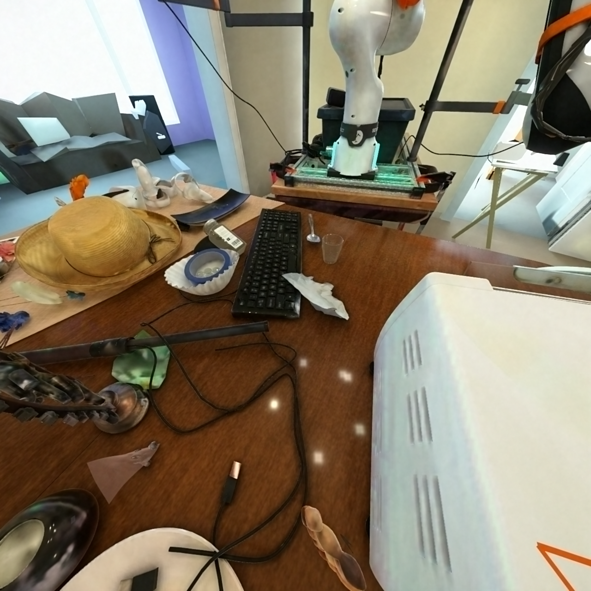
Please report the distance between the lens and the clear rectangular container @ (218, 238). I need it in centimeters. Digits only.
51.2
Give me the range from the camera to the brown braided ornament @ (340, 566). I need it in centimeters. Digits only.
15.2
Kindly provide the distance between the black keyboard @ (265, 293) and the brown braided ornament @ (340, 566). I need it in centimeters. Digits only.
35.8
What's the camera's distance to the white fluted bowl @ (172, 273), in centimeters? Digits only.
46.3
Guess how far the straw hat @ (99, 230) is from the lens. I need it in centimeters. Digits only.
40.3
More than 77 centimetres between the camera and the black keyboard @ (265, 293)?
Nope.
